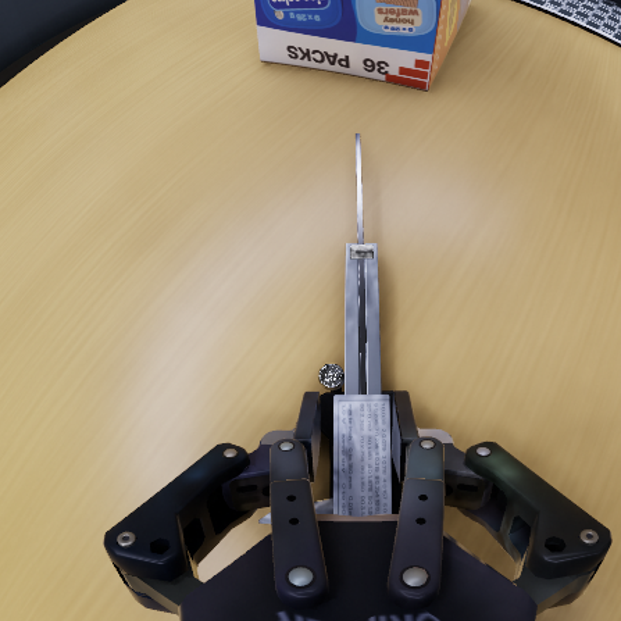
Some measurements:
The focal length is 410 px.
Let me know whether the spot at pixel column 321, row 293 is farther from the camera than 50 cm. no
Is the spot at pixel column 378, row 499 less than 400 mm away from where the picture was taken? yes
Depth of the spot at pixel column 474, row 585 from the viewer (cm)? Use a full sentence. The depth of the spot at pixel column 474, row 585 is 7.8 cm.
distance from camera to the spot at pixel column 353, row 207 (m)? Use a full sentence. The spot at pixel column 353, row 207 lies at roughly 0.243 m from the camera.
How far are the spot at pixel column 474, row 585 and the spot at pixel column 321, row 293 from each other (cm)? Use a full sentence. Going straight from the spot at pixel column 474, row 585 to the spot at pixel column 321, row 293 covers 16.3 cm.
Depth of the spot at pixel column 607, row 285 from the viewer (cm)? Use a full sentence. Looking through the camera, the spot at pixel column 607, row 285 is about 20.0 cm away.
